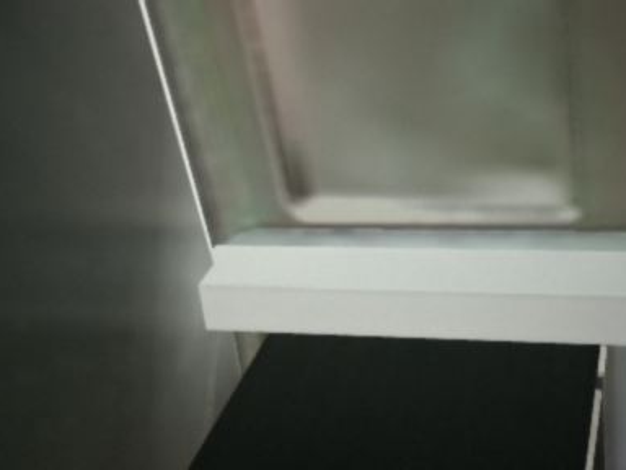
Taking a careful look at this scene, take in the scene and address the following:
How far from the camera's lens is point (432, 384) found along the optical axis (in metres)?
0.395

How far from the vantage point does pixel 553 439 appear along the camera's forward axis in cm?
35.9

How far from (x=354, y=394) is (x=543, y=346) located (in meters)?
0.070

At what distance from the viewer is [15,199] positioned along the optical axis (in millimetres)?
293

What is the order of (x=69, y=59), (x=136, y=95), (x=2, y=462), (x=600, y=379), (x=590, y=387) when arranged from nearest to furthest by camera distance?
(x=2, y=462) → (x=69, y=59) → (x=136, y=95) → (x=590, y=387) → (x=600, y=379)

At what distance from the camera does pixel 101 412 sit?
33.9 centimetres

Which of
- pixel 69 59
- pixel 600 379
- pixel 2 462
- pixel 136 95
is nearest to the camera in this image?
pixel 2 462

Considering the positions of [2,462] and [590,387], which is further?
[590,387]

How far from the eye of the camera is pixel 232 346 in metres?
0.436

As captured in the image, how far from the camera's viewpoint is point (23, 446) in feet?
0.980

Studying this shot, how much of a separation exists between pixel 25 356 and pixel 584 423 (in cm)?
17.5

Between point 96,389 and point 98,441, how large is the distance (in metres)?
0.015

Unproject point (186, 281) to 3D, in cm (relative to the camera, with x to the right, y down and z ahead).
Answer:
(-4.3, 1.6, 39.5)

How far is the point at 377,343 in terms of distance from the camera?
423mm

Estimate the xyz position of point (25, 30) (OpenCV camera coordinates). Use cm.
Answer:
(-7.3, -5.2, 29.6)

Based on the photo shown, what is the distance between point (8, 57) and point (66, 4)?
0.033m

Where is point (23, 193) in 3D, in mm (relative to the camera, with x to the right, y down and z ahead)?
(-74, -11, 297)

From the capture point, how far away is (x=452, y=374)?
39.9cm

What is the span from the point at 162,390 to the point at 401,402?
0.261ft

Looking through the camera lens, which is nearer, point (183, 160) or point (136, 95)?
point (136, 95)

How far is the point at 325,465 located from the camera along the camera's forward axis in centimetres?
36.2

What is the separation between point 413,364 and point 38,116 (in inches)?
6.60

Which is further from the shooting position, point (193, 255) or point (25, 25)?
point (193, 255)
